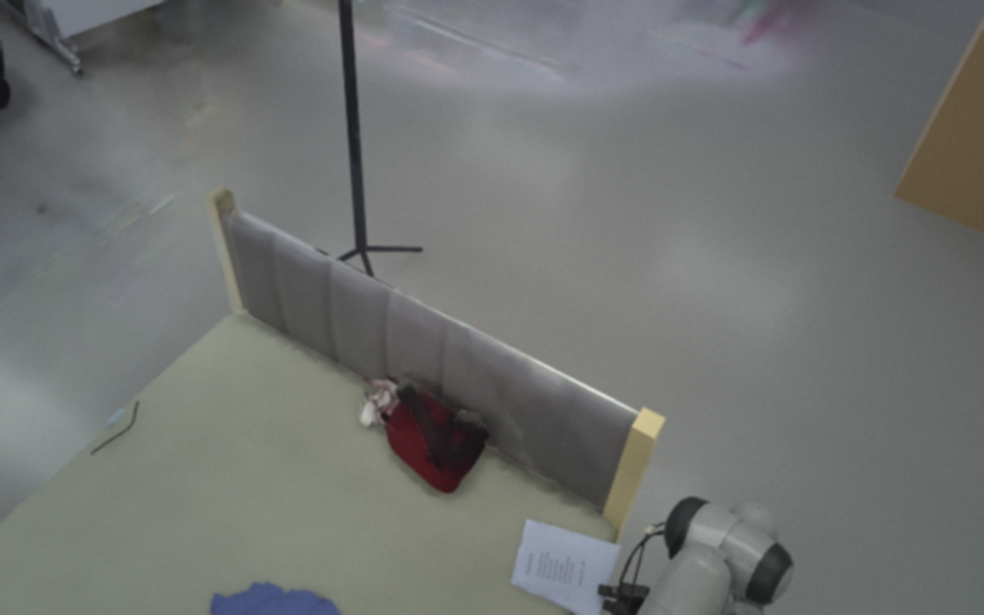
(1) Does the dark red bag located at (452, 435) fit in 0.32 metres of space side to side?
A) Yes
B) No
Solution: A) Yes
(2) Quick one: depth of the paper located at (577, 560)?
A) 3.65 metres
B) 6.77 metres
C) 1.06 metres
D) 1.96 metres
Solution: D) 1.96 metres
